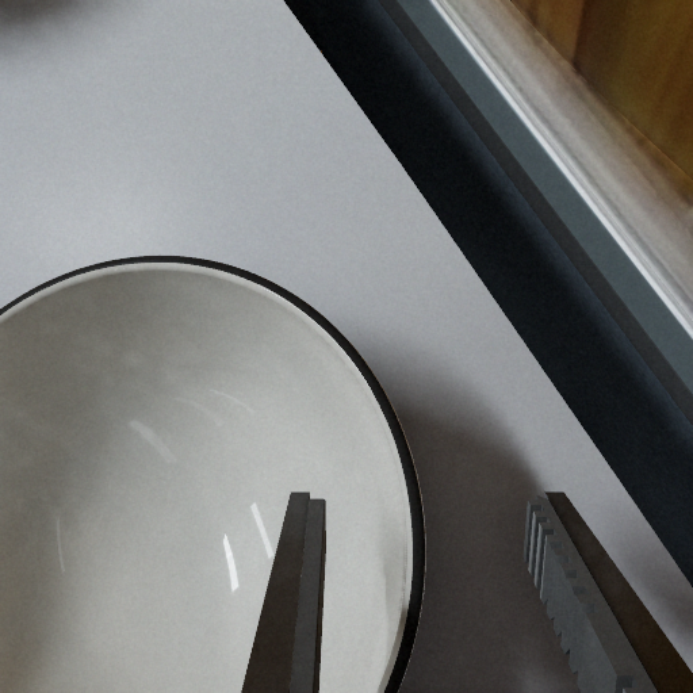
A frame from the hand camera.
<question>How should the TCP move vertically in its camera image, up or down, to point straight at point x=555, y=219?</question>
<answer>Up.</answer>
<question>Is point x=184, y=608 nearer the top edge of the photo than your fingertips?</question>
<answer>No.</answer>
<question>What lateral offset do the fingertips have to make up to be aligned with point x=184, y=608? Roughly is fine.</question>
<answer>Left: 6 centimeters.</answer>
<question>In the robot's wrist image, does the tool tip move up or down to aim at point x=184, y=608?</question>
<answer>Down.</answer>
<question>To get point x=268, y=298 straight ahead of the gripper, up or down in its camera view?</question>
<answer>Up.</answer>
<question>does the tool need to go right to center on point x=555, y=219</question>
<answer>Yes.</answer>
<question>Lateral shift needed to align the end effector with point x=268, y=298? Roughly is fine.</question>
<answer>Left: 3 centimeters.</answer>
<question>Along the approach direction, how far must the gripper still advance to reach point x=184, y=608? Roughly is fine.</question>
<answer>About 4 centimeters.</answer>
